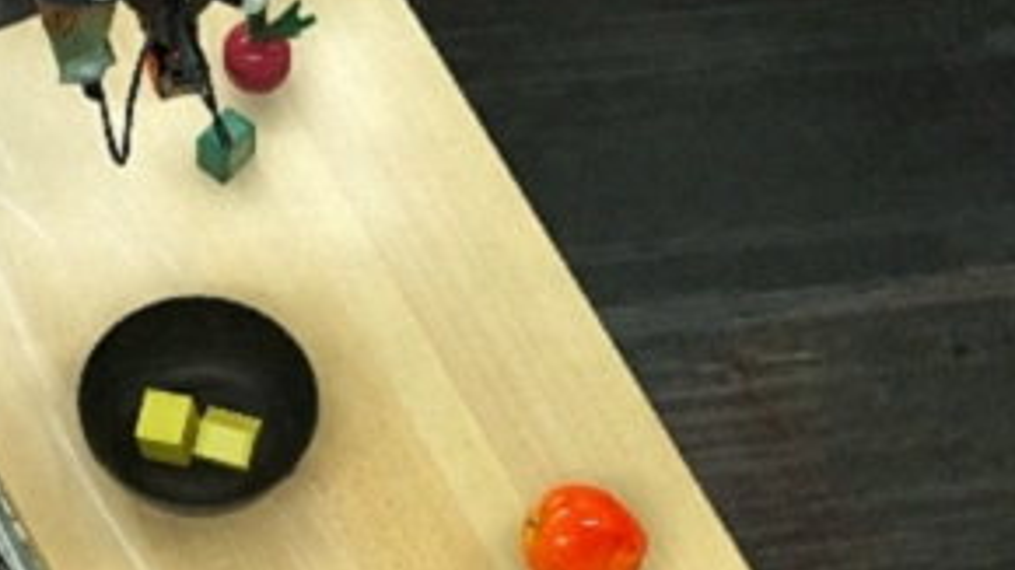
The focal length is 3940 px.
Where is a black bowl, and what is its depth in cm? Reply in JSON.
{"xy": [236, 354], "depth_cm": 285.1}
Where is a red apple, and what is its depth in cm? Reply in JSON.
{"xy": [558, 526], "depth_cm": 276.8}
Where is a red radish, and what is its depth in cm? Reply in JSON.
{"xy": [250, 47], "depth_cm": 291.9}
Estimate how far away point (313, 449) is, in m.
2.85
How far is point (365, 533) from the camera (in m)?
2.83
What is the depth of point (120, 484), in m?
2.75
